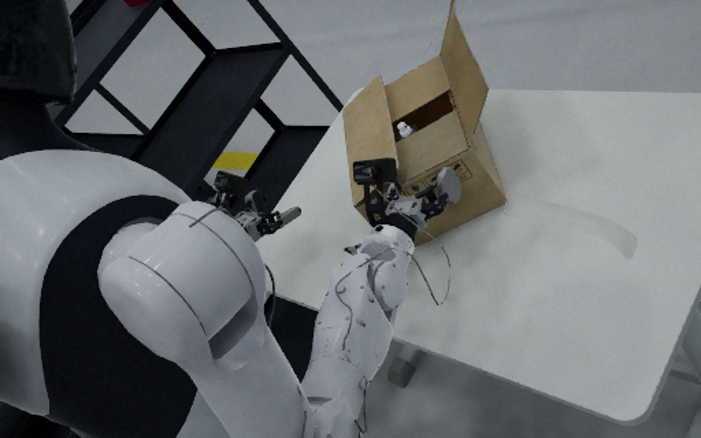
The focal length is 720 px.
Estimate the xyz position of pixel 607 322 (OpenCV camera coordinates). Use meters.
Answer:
(0.383, 0.154, 1.071)

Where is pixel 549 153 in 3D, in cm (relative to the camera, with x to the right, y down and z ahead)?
(37.2, -12.1, 134.2)

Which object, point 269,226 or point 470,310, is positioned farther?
point 269,226

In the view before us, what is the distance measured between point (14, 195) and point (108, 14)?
128.4cm

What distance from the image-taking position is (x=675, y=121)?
1225 millimetres

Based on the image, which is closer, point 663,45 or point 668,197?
point 668,197

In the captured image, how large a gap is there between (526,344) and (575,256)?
0.557 ft

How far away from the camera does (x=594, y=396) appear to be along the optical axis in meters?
1.01

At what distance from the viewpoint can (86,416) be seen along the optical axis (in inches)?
31.00

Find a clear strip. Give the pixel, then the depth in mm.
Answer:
[538,210], 1252 mm

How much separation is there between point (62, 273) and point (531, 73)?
2.04m

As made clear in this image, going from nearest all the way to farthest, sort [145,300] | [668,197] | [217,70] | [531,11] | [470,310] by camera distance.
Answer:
[145,300]
[668,197]
[470,310]
[217,70]
[531,11]

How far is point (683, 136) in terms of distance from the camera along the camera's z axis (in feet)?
3.93

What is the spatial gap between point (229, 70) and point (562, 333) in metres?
1.33

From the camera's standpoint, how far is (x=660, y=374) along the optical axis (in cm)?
98.1

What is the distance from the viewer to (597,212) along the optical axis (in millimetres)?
1201

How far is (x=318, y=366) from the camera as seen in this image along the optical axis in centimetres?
92.2

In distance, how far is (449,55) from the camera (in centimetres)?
136.8
